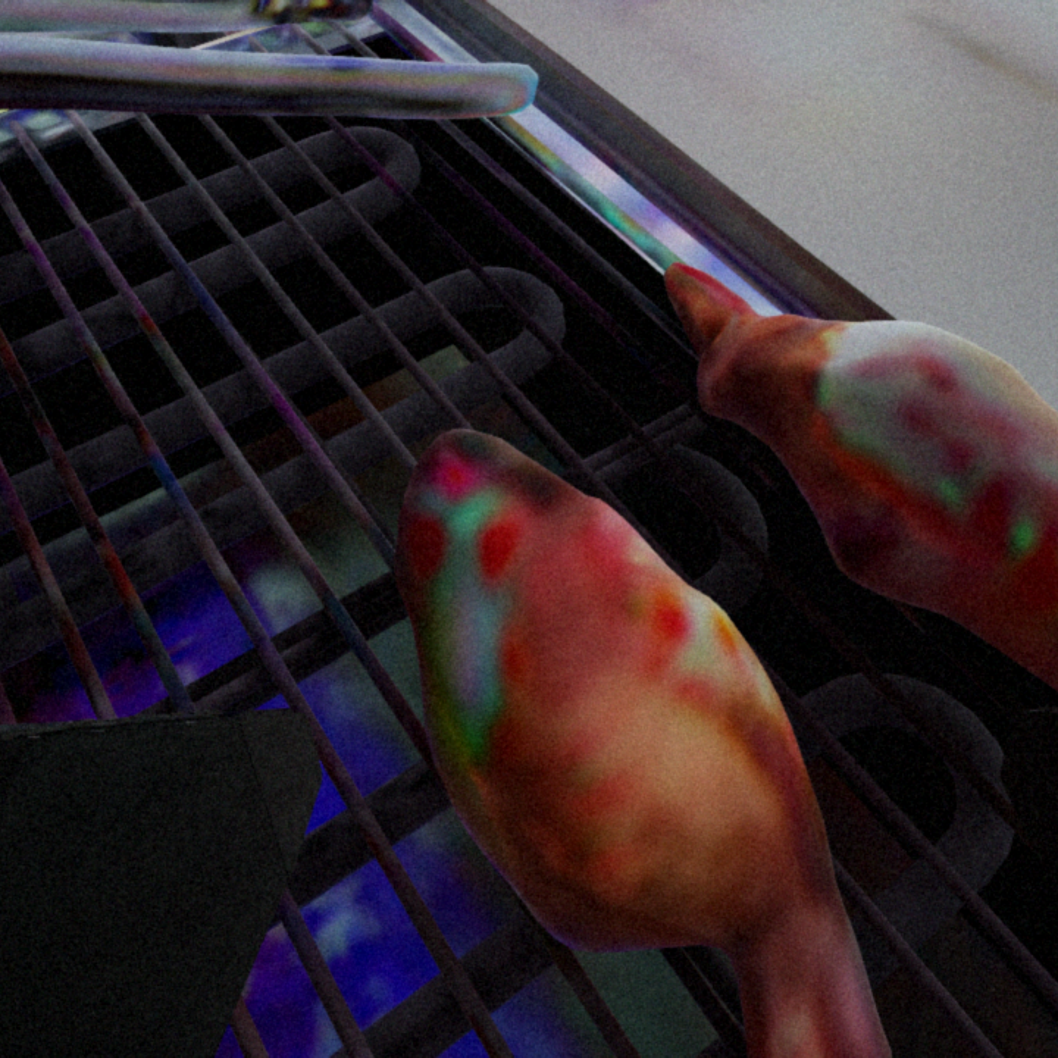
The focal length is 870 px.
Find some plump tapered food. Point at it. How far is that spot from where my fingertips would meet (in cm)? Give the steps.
Where the fingertips would meet: pixel (662, 697), depth ≈ 10.4 cm
Plump tapered food: pixel (547, 600), depth ≈ 15.0 cm
Ahead = object depth - fingertip depth = 15.0 - 10.4 = 4.6 cm
Right of the fingertips ≈ -1.7 cm
Down from the fingertips ≈ -0.8 cm
Straight-line distance = √(ahead² + right² + down²) = √(4.6² + (-1.7)² + (-0.8)²) = 5.0 cm
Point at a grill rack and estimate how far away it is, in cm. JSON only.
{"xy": [309, 641], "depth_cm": 19.3}
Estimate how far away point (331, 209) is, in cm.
29.4
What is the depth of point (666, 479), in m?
0.243
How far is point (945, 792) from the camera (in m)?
0.284
